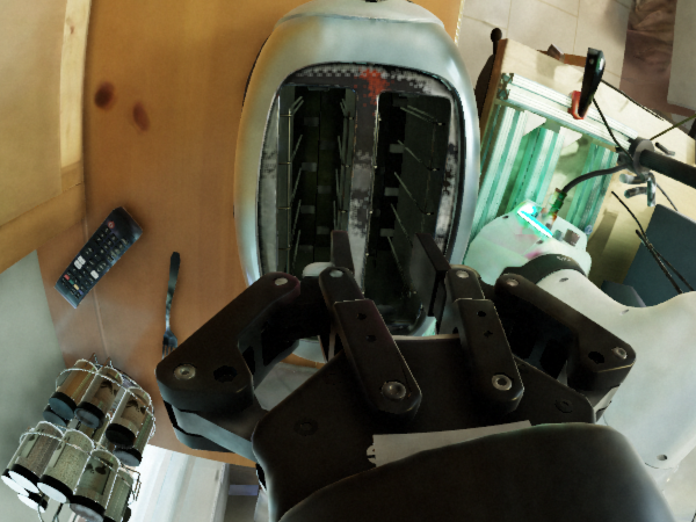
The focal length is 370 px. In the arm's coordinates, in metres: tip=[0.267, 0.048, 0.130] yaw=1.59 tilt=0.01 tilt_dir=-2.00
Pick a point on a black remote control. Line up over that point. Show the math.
Black remote control: at (93, 265)
Where the gripper would land: (355, 170)
Gap right in the image ≈ -0.299 m
Gap up in the image ≈ -0.131 m
Image right, in the arm's axes = (cos(yaw), sin(yaw)) = (cos(1.59), sin(1.59)) = (-0.019, 1.000)
Image up, in the arm's axes = (-sin(yaw), cos(yaw)) = (-1.000, -0.019)
Move = gap right × image right + gap up × image up = -0.299 × (-0.019, 1.000) + (-0.131) × (-1.000, -0.019) = (0.137, -0.297) m
Target = tip + move = (0.267, 0.048) + (0.137, -0.297) = (0.404, -0.249) m
Length of the move = √(0.137² + (-0.297)²) = 0.327 m
Lined up before the move (within 0.02 m)? 0.327 ≥ 0.02, so no
